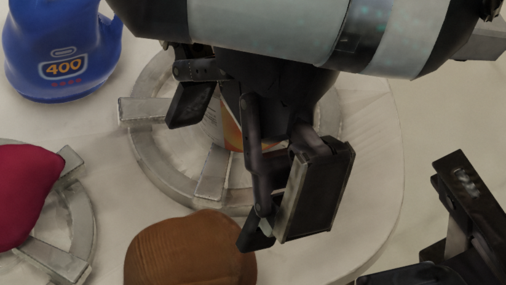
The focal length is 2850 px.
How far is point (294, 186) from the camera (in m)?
1.48
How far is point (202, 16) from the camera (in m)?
1.29
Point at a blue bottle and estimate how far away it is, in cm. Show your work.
Location: (69, 42)
Endpoints: (1, 37), (123, 26)
Apparent size = sqrt((123 - 1)^2 + (37 - 26)^2) = 122 px
True size ≈ 7.5 cm
Depth = focal length * true size / apparent size = 2850 * 7.5 / 122 = 175.2 cm
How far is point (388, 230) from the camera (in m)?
1.71
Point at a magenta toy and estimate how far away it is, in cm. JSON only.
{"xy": [2, 201], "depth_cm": 166.0}
